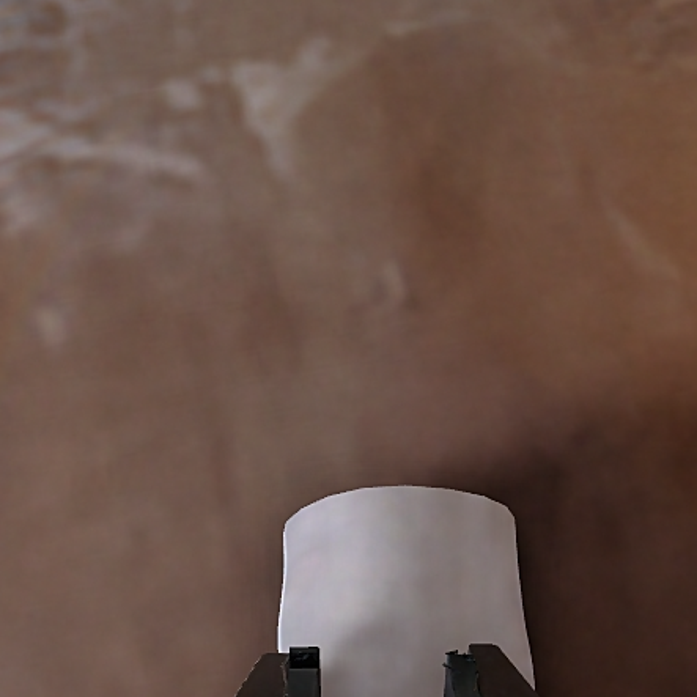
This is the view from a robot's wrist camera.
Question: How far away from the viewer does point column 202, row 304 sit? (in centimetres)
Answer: 15.0

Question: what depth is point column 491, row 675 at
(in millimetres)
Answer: 91

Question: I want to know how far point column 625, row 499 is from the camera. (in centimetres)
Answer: 14.0

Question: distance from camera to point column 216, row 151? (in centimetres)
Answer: 16.0

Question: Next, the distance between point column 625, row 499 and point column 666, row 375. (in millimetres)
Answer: 18

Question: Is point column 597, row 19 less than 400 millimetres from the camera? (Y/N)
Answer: Y

